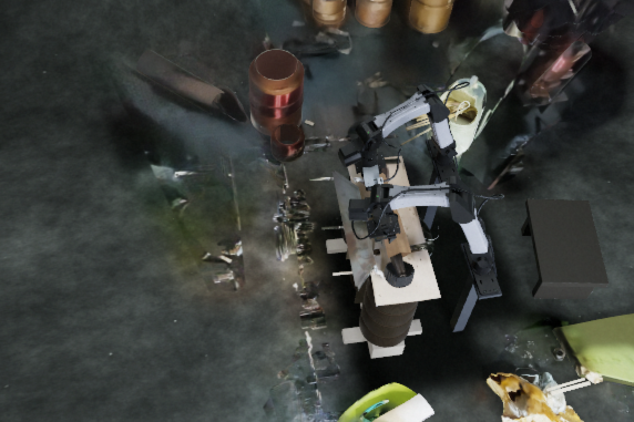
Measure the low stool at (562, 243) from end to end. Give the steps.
True size ≈ 40.0 cm
Edge pixels: (554, 199), (572, 299)
Apparent size = √((572 − 554)² + (299 − 199)²) = 102 px
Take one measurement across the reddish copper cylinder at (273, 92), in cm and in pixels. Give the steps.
True size ≈ 22.9 cm
Edge pixels: (249, 92), (303, 92)
Apparent size = 303 − 249 = 54 px
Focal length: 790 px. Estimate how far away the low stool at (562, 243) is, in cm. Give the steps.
Depth = focal length × true size ÷ apparent size = 790 × 40.0 ÷ 102 = 309.8 cm
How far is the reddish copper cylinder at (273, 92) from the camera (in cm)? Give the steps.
Depth = focal length × true size ÷ apparent size = 790 × 22.9 ÷ 54 = 335.0 cm
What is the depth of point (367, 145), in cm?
249.9
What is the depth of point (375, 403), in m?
2.780
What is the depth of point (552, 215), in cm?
313.8
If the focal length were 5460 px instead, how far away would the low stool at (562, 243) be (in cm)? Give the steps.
Depth = focal length × true size ÷ apparent size = 5460 × 40.0 ÷ 102 = 2141.2 cm
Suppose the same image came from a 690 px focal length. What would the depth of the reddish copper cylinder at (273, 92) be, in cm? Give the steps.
Depth = focal length × true size ÷ apparent size = 690 × 22.9 ÷ 54 = 292.6 cm
